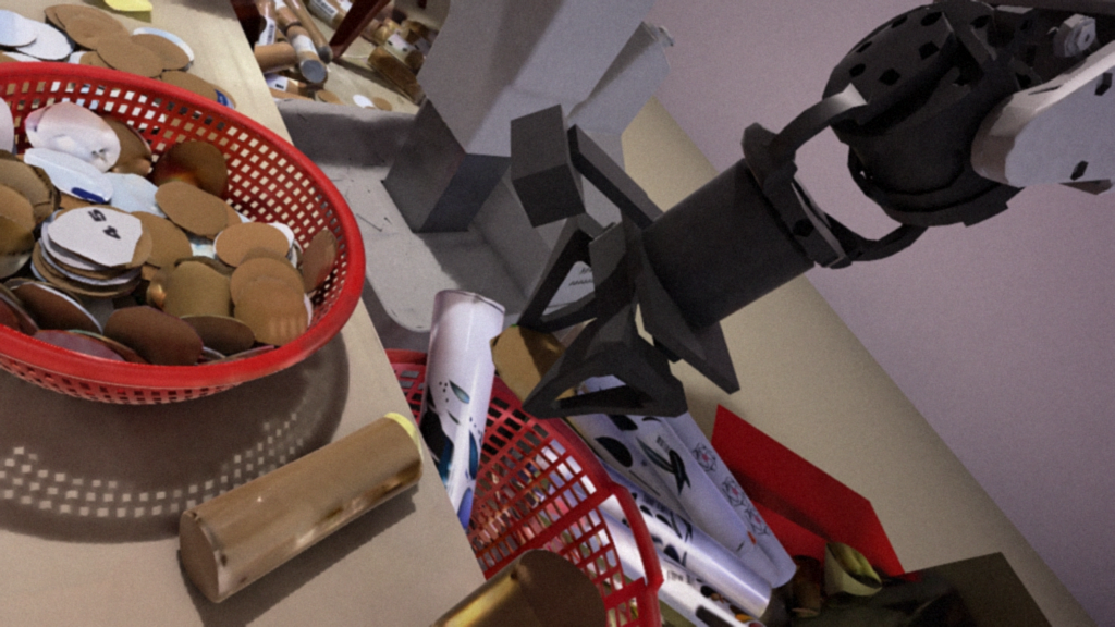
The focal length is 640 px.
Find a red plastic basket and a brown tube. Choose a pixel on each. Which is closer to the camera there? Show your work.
Red plastic basket: pixel (49, 364), depth ~ 33.5 cm
Brown tube: pixel (279, 501), depth ~ 40.7 cm
Depths: 33.5 < 40.7
Closer: red plastic basket
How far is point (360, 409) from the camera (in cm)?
54.4
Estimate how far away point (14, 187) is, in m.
0.402
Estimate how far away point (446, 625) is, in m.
0.390
